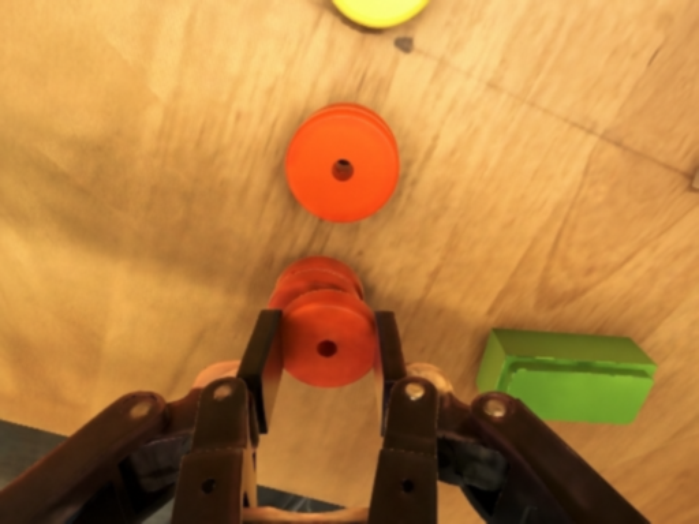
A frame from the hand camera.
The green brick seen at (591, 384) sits 17.3 centimetres from the camera.
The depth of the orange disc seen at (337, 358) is 14.9 centimetres.
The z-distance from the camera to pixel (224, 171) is 15.8 centimetres.
